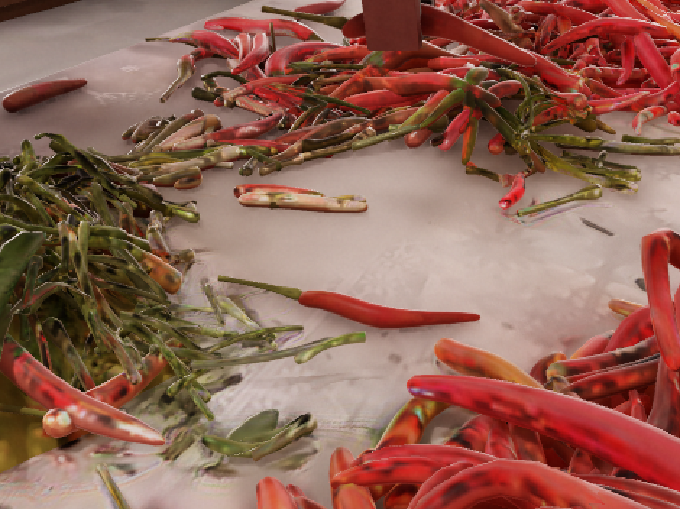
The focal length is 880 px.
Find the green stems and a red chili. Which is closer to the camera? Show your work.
Green stems: at (162, 135), depth ≈ 43.1 cm
Red chili: at (439, 25), depth ≈ 30.2 cm
Comparison: 30.2 < 43.1
Closer to the camera: red chili
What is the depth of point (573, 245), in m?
0.37
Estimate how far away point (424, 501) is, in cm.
21.1
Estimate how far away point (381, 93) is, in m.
0.47
